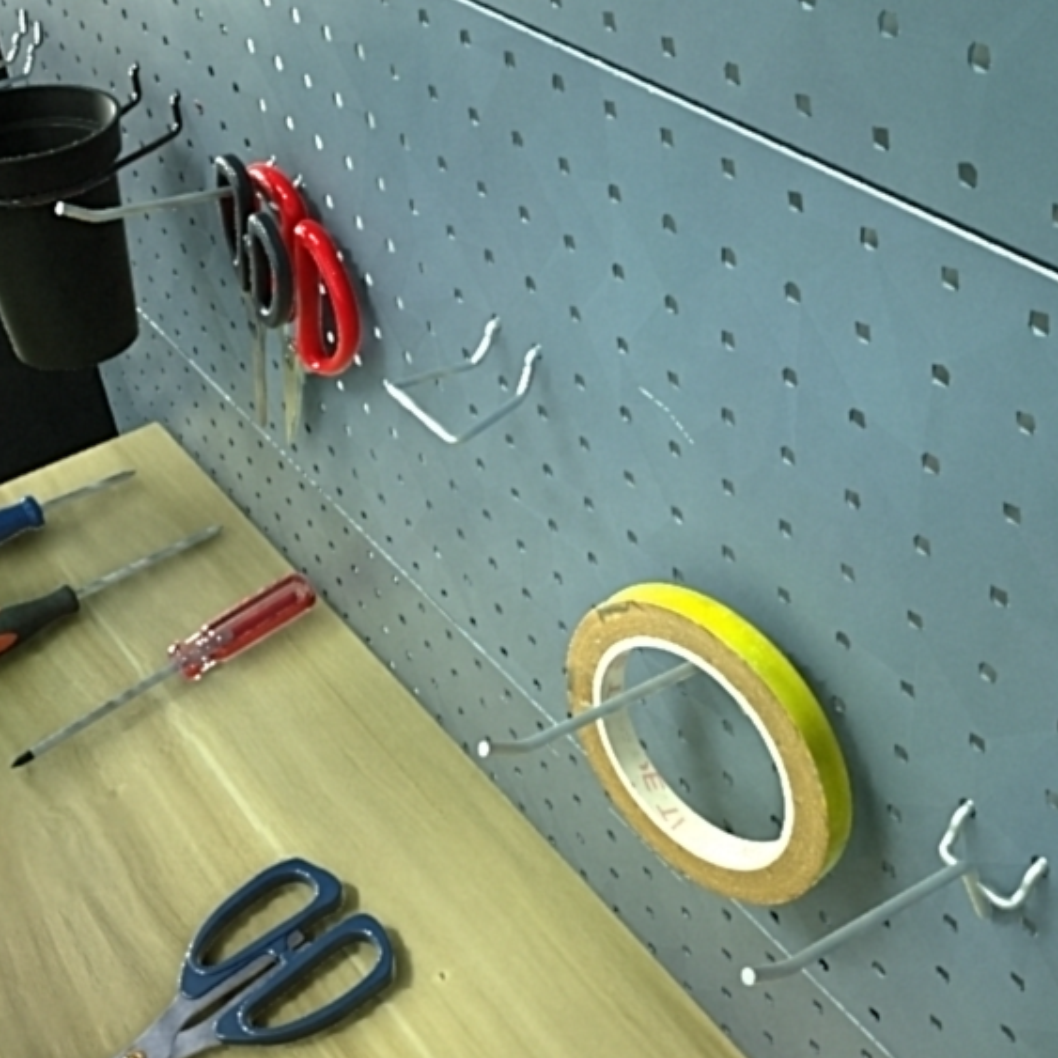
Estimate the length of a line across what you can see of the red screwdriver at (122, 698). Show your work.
Physical span ≈ 17.9 cm
Endpoints: (10, 766), (311, 584)
Apparent span = √((311 − 10)² + (766 − 584)²) = 352 px
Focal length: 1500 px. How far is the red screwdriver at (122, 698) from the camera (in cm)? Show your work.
Distance from the camera = focal length × physical span / apparent span = 1500 × 17.9 / 352 = 76.3 cm
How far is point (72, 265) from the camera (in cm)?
70.6
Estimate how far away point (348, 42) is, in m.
0.526
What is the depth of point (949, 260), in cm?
32.3
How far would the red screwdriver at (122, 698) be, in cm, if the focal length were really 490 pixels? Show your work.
Distance from the camera = focal length × physical span / apparent span = 490 × 17.9 / 352 = 24.9 cm
